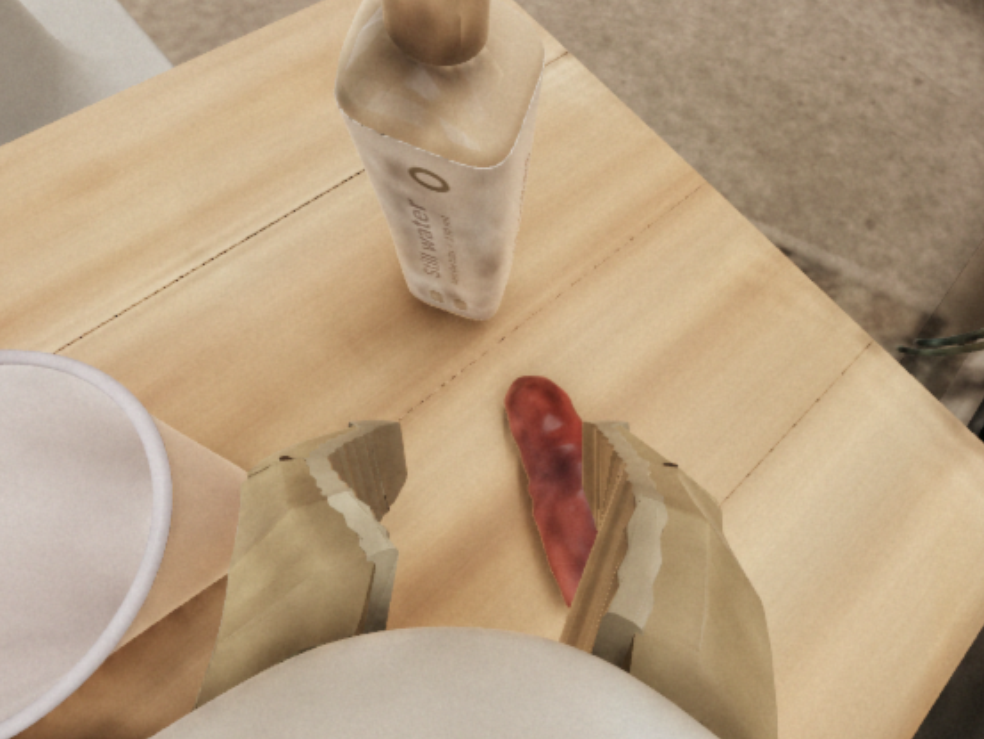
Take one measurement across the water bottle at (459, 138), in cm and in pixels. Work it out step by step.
True size: about 6.0 cm
Opposite edges: (343, 121), (531, 149)
Size in pixels = sqrt((531 - 343)^2 + (149 - 121)^2) = 190 px
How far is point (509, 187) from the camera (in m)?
0.145
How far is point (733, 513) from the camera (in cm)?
25.3
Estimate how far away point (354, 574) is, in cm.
7.4
